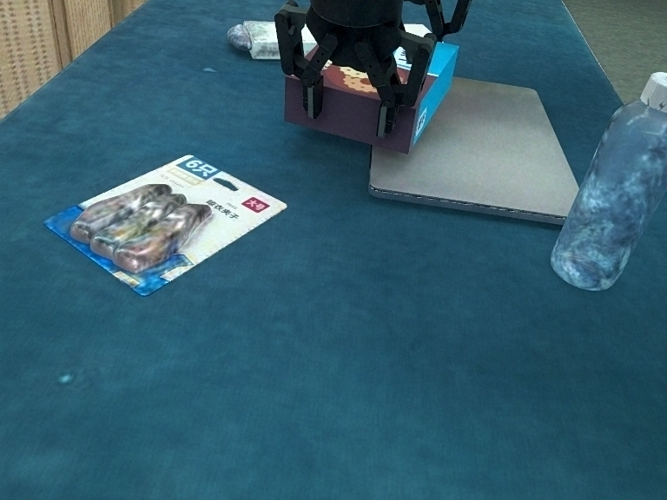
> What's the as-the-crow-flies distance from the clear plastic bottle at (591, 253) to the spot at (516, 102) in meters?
0.336
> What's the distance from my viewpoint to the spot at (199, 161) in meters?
0.597
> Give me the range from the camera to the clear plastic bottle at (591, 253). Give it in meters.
0.489
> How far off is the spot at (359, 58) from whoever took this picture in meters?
0.507
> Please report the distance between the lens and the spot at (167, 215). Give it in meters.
0.508
